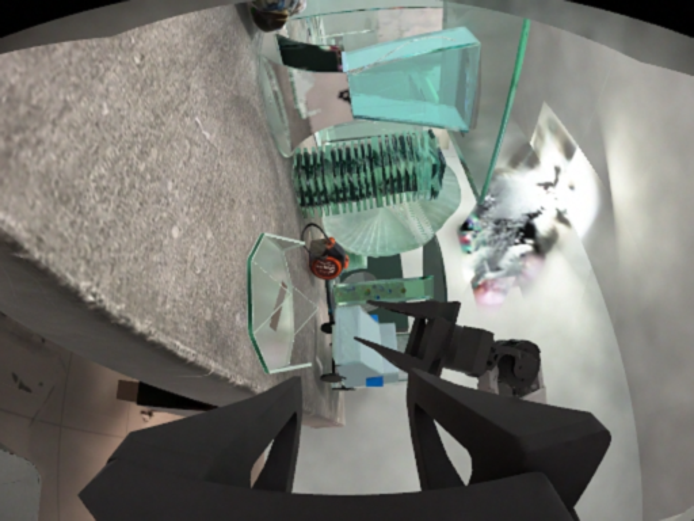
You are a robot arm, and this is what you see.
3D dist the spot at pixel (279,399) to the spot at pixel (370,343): 28.5 cm.
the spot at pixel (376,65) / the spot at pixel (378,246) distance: 39.5 cm.
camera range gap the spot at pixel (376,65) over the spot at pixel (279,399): 28.3 cm.
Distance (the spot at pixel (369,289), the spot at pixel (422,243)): 18.5 cm.
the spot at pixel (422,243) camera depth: 66.6 cm.
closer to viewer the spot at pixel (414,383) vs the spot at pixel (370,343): The spot at pixel (414,383).
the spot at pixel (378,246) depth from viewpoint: 69.2 cm.
